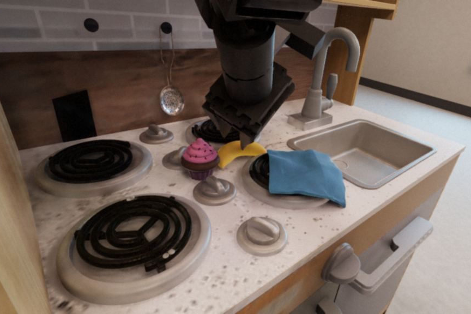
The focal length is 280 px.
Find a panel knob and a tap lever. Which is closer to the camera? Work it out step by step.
Panel knob: at (347, 260), depth ≈ 35.2 cm
Tap lever: at (330, 86), depth ≈ 59.9 cm
Compare the depths: 35.2 < 59.9
Closer to the camera: panel knob
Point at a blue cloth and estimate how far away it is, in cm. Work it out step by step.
Location: (319, 179)
Edges: (269, 166), (343, 181)
Apparent size = √((343 − 269)² + (181 − 166)²) = 76 px
Physical size ≈ 10.2 cm
Distance from the camera = focal length × physical size ÷ apparent size = 280 × 10.2 ÷ 76 = 37.6 cm
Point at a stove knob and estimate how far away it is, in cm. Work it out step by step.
Location: (254, 229)
Edges: (245, 229), (279, 233)
Apparent size = √((279 − 245)² + (233 − 229)²) = 34 px
Physical size ≈ 3.5 cm
Distance from the camera = focal length × physical size ÷ apparent size = 280 × 3.5 ÷ 34 = 28.8 cm
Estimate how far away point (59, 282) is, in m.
0.234
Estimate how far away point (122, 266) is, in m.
0.235
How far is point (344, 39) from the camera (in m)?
0.494
